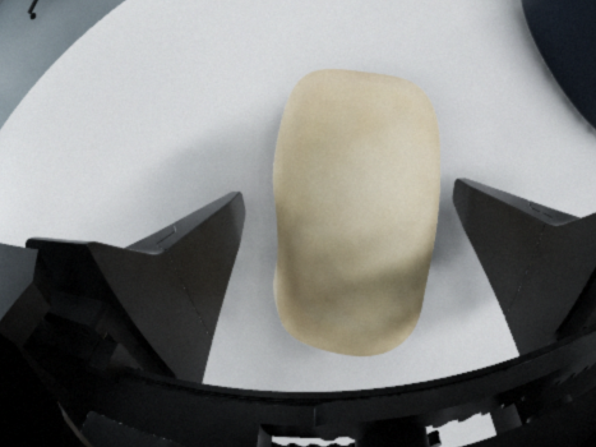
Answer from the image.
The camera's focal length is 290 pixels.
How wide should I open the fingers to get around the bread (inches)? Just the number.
2.2
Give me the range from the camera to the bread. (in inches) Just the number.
3.6
